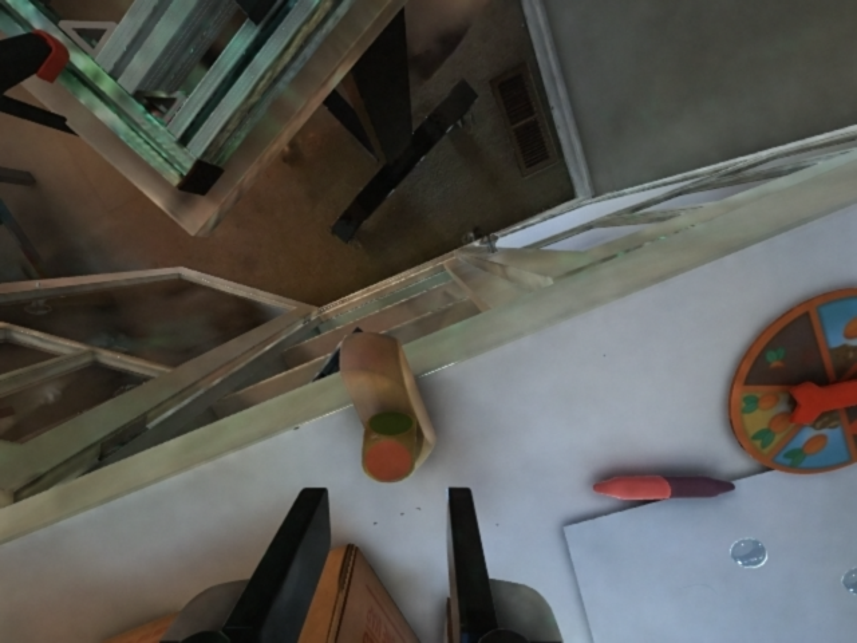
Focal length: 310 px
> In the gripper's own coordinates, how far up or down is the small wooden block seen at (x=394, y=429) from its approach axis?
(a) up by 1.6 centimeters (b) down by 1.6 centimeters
a
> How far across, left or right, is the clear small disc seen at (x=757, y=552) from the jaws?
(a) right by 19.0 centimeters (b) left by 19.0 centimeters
a
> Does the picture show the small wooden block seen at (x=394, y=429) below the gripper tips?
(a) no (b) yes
a
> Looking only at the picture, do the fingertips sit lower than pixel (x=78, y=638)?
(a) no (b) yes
a
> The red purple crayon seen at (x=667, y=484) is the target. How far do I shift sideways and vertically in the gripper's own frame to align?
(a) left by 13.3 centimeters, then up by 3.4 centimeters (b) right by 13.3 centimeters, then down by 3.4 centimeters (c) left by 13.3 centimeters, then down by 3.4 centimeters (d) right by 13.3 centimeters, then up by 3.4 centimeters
b
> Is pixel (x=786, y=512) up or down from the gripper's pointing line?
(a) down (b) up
a
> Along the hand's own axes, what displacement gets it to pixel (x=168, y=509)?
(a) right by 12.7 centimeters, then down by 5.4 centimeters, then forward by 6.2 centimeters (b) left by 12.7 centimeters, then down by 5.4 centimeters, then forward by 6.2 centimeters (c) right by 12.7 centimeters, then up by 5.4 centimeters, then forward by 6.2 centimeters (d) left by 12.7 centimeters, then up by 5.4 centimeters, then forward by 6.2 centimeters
b
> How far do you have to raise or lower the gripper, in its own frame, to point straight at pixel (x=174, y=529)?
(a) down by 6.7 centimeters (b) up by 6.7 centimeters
a
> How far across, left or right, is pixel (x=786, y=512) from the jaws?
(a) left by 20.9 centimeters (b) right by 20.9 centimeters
b
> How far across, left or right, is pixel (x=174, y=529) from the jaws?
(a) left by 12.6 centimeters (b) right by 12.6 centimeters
a
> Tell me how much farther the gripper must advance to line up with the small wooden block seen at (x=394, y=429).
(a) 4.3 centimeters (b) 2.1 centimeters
b
